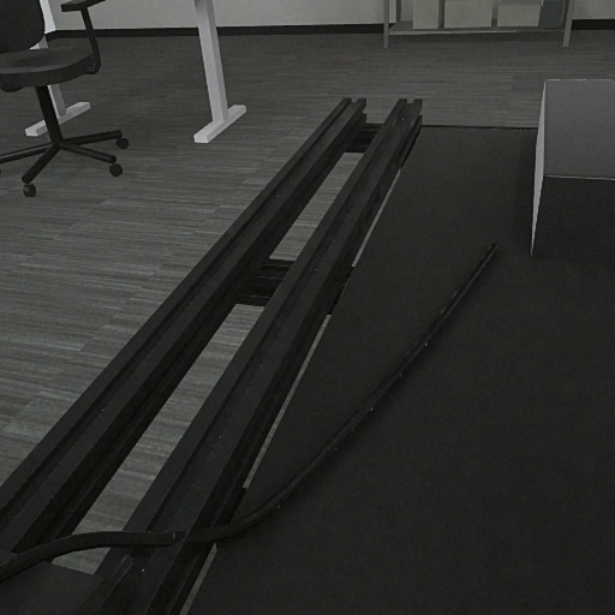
Which object has the greater depth, point (507, 567) or point (506, 423)?
Answer: point (506, 423)
What's the range from the camera to point (611, 222)?
Answer: 45.2 cm
How far off is point (369, 153) from whoever took this picture?
Answer: 63.6 cm
Can you tell how far point (308, 254) is from the camera?
Answer: 47.0 cm
Estimate the camera's range to point (195, 322).
Answer: 41.3 cm
I'd like the distance from the camera to point (292, 434).
Answer: 34.9 cm
How far is point (611, 222) to point (369, 153)?
Answer: 26.0 cm
